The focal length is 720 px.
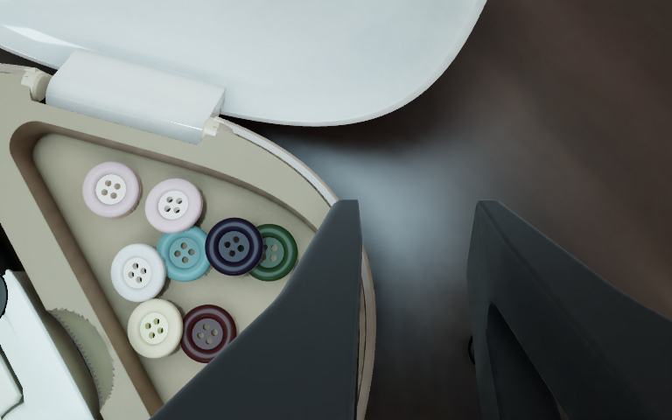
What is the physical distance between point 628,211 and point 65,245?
0.129 meters

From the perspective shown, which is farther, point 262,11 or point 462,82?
point 462,82

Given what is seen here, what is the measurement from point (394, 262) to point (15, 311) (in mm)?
85

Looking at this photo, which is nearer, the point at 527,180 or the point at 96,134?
the point at 96,134

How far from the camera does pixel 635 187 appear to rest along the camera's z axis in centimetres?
17.7

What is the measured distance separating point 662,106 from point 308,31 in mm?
96

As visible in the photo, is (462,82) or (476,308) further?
(462,82)

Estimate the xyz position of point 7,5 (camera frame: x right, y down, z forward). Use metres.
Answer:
(-0.066, -0.041, 0.145)

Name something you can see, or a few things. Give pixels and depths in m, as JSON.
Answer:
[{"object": "pale pink button", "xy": [185, 191], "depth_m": 0.140}, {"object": "green button", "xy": [288, 252], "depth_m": 0.139}, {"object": "dark purple button", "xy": [248, 231], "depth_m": 0.137}, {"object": "ivory button", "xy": [168, 337], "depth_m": 0.136}, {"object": "white button", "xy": [156, 280], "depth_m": 0.137}]

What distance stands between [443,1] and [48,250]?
0.082 metres

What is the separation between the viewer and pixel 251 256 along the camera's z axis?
0.137 meters

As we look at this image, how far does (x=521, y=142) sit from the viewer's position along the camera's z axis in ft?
0.584

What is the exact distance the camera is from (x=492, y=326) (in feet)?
0.307

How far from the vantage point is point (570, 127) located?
0.586 ft

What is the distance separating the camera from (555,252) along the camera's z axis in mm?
79

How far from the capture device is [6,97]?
0.135 meters

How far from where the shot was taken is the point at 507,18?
0.595 ft

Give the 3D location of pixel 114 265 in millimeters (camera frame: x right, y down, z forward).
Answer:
(-42, 11, 139)
